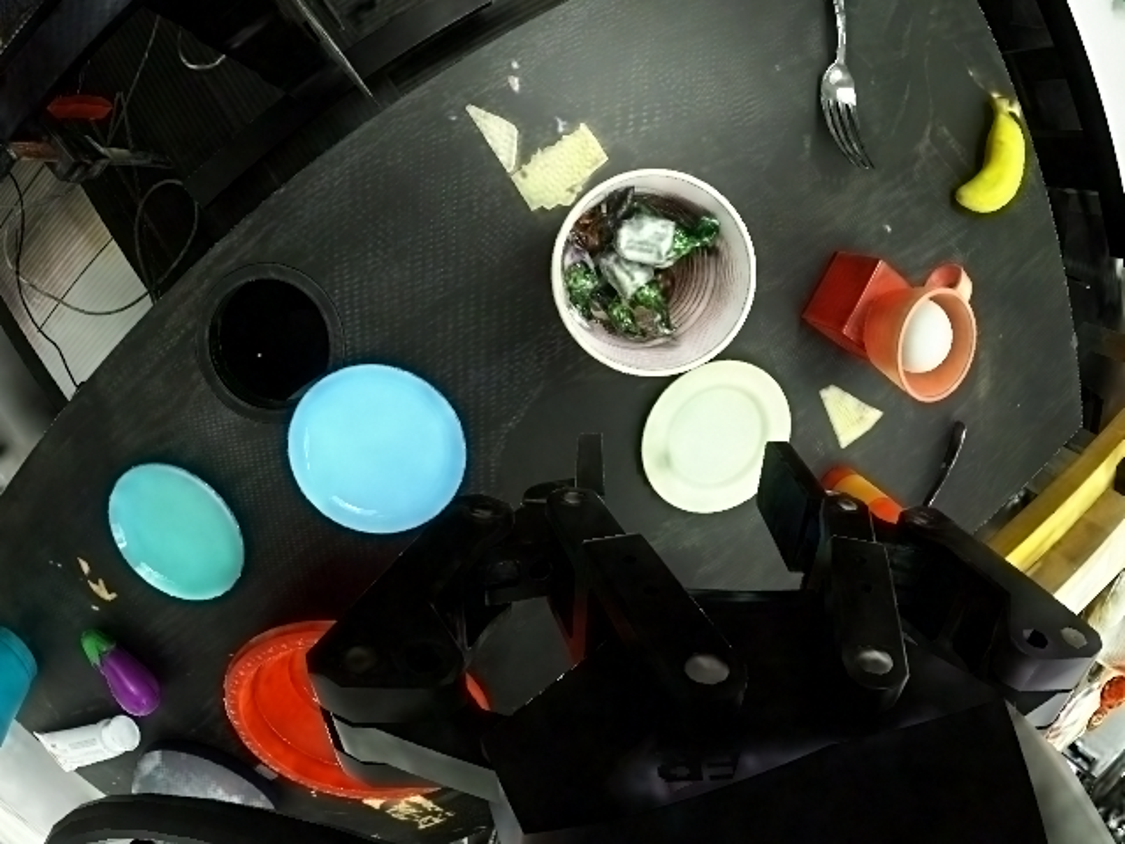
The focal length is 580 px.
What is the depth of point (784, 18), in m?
0.261
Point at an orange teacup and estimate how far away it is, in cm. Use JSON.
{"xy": [886, 334], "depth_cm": 25.4}
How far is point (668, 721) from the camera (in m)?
0.069
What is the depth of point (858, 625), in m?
0.077
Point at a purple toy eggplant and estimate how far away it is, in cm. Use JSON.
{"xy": [120, 676], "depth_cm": 30.9}
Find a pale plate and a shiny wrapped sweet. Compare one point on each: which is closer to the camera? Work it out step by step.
Pale plate: at (689, 421), depth ≈ 33.5 cm
Shiny wrapped sweet: at (651, 243), depth ≈ 22.0 cm
Depths: 22.0 < 33.5
Answer: shiny wrapped sweet
